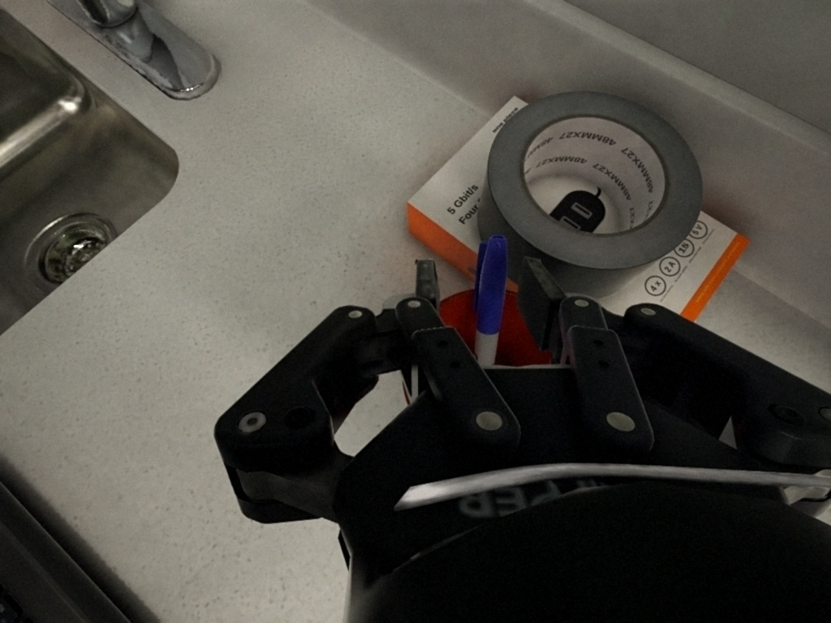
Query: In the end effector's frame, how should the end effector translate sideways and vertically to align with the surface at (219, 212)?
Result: Left 189 mm, down 15 mm
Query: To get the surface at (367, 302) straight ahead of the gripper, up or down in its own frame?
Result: Down
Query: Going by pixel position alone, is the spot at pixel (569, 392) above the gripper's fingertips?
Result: No
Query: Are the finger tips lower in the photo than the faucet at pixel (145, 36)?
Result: Yes
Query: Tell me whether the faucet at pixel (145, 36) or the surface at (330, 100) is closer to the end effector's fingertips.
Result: The surface at (330, 100)
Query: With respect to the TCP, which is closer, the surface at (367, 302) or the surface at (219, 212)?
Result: The surface at (367, 302)
